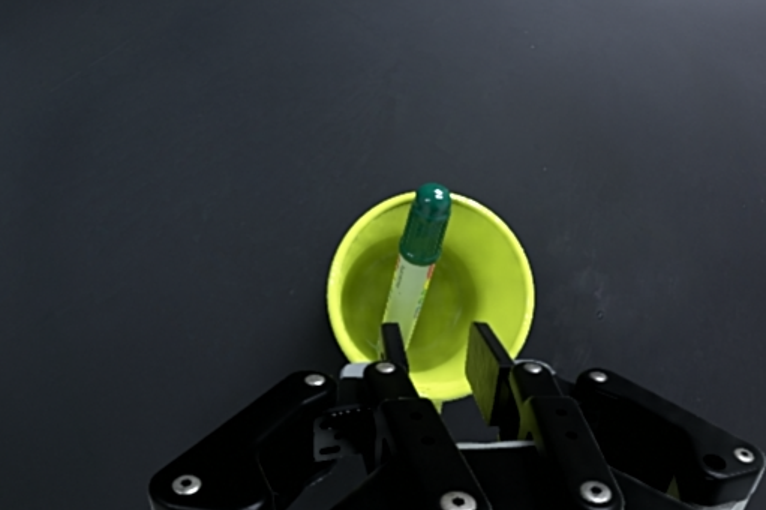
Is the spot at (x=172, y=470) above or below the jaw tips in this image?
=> below
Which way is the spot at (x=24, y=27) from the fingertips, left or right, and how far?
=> 0.300 metres to the left
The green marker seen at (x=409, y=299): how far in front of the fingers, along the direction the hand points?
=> around 0.050 metres
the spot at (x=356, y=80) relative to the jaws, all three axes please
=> 0.026 metres to the left, 0.111 metres up, 0.168 metres forward
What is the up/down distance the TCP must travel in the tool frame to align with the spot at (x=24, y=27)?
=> 0.187 metres up
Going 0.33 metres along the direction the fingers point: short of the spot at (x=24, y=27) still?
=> no
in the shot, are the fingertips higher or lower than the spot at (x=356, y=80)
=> lower
